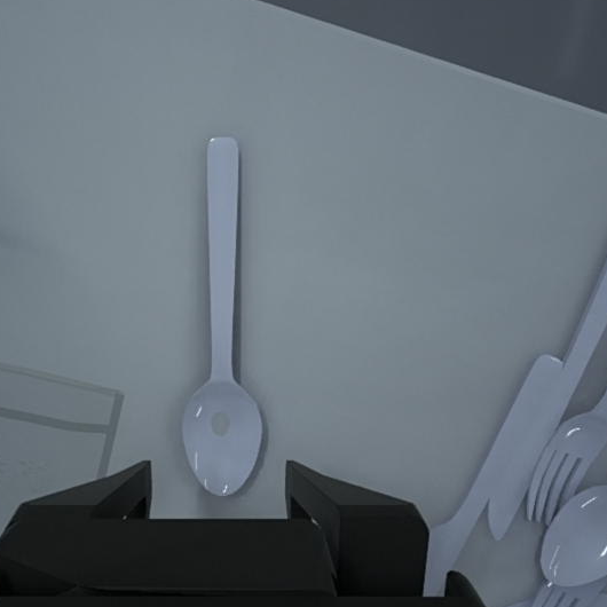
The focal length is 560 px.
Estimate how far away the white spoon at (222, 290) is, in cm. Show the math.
Actual span ≈ 15.1 cm
Edge pixels: (222, 137), (222, 495)
Span in the image = 495 - 137 = 358 px
Depth = focal length · actual span / span in the image = 560 · 15.1 / 358 = 23.6 cm
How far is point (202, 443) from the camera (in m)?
0.245
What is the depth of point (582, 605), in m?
0.262
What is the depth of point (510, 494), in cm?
25.1
